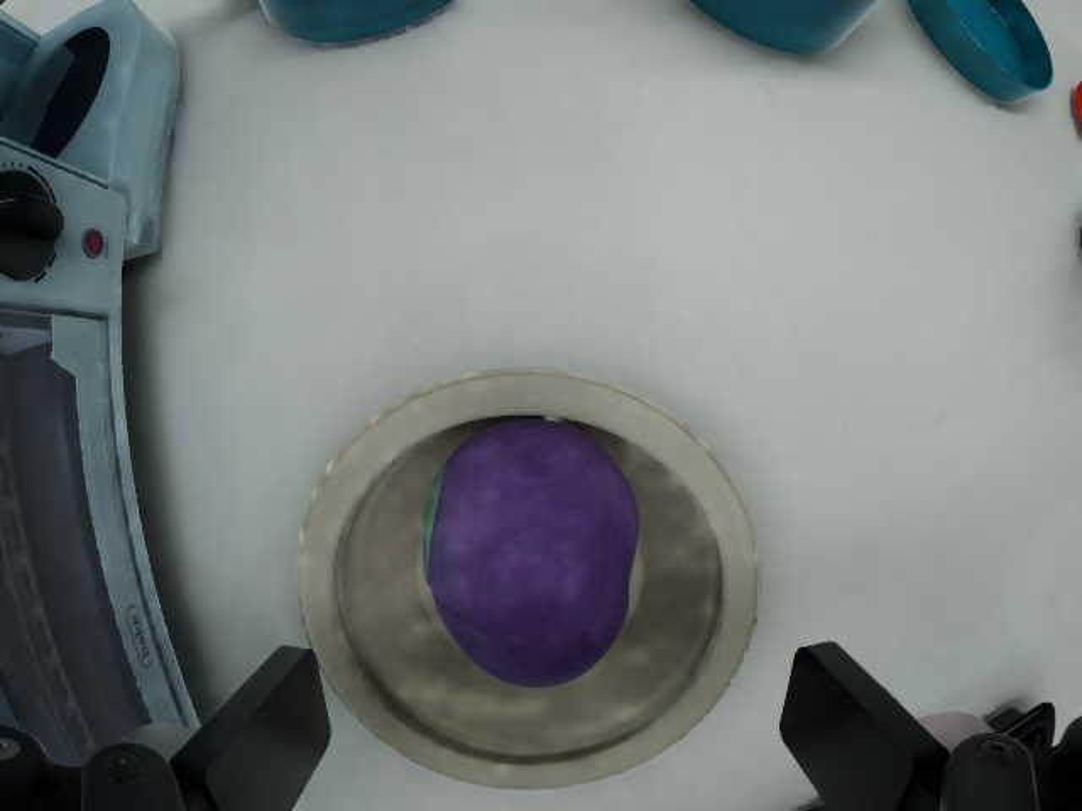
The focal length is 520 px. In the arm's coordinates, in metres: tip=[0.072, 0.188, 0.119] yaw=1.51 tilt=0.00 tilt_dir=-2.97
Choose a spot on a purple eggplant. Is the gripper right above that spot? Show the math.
Purple eggplant: at (511, 511)
Where the gripper would land: (555, 603)
Offset right in the picture: about -0.011 m
Offset up in the picture: about 0.024 m
Picture right, in the arm's axes = (cos(yaw), sin(yaw)) = (cos(1.51), sin(1.51)) = (0.061, 0.998)
Picture up, in the arm's axes = (-sin(yaw), cos(yaw)) = (-0.998, 0.061)
Move = offset right * picture right + offset up * picture up = -0.011 * (0.061, 0.998) + 0.024 * (-0.998, 0.061) = (-0.025, -0.010) m
New position = tip + move = (0.072, 0.188) + (-0.025, -0.010) = (0.047, 0.178) m
Length of the move = sqrt((-0.025)^2 + (-0.010)^2) = 0.027 m
Lined up (within 0.02 m)? 0.027 >= 0.02, so no
